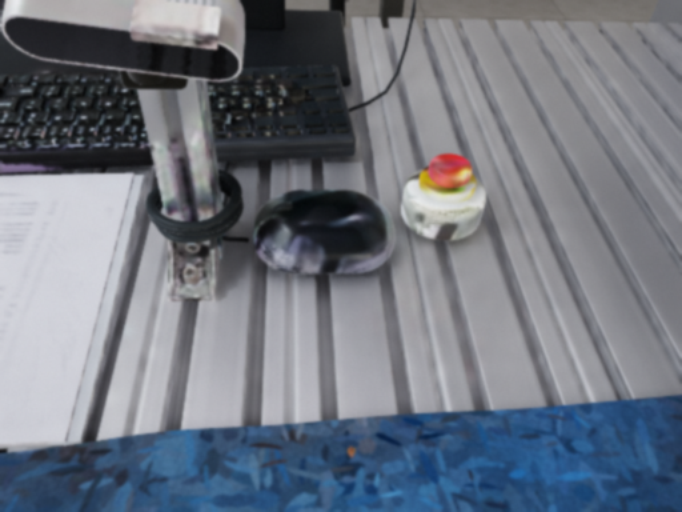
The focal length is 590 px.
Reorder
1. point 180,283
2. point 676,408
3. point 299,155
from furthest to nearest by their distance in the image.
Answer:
1. point 299,155
2. point 180,283
3. point 676,408

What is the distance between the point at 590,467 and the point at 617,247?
6.88 inches

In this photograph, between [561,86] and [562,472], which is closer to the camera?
[562,472]

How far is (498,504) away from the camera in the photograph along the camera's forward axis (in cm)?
27.2

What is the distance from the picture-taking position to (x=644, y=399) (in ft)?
1.033

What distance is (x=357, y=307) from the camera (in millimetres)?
354

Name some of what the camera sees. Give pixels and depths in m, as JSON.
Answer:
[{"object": "computer mouse", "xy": [349, 231], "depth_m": 0.356}, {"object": "emergency stop button", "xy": [453, 188], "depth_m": 0.381}]

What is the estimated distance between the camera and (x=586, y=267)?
0.386 meters

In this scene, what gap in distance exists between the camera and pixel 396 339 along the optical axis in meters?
0.353

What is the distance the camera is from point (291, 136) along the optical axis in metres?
0.441

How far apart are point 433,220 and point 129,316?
0.196m

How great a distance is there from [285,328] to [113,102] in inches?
9.72

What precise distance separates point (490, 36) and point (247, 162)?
32.7cm

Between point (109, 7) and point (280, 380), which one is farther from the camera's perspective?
point (280, 380)

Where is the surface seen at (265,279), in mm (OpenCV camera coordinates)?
(-49, 15, 382)

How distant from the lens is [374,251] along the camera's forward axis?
14.19 inches

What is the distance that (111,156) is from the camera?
42.5 centimetres

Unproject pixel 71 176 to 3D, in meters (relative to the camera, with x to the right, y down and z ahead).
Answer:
(-0.193, -0.057, 0.421)
